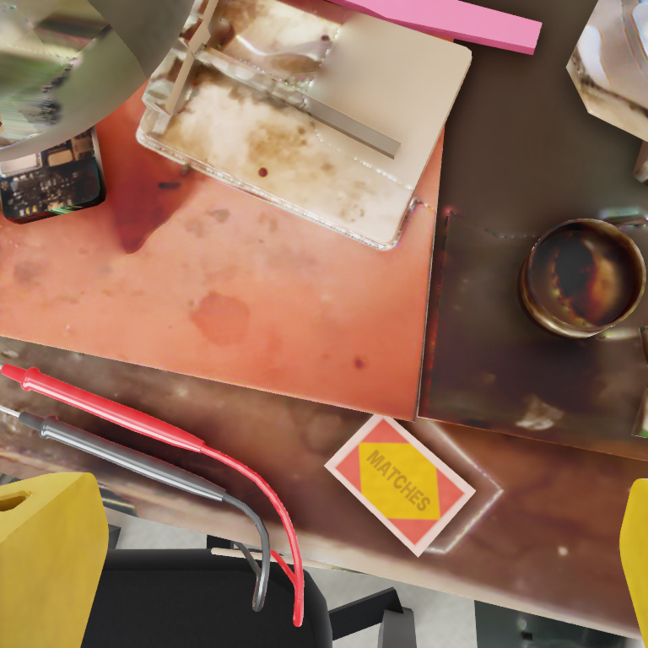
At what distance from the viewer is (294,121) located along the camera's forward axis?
0.292 metres

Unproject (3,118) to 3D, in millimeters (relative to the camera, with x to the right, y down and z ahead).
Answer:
(-58, -37, 127)

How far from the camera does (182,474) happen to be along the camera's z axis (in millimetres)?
294

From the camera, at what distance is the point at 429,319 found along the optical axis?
284 mm

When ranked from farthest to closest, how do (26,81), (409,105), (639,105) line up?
(409,105), (639,105), (26,81)

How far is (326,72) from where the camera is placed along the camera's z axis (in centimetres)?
29.4

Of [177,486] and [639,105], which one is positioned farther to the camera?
[177,486]

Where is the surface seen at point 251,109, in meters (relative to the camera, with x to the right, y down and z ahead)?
(-0.031, -0.091, 0.295)

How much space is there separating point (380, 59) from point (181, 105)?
8.7 cm

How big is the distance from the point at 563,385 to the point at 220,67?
192mm

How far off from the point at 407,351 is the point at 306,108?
0.354 feet

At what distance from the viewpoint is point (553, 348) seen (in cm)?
27.7

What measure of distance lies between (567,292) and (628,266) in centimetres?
2.4

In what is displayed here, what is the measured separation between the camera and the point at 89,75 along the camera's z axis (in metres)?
0.128

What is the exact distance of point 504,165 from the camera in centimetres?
29.0

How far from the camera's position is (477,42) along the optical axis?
294 mm

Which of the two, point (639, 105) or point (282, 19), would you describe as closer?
point (639, 105)
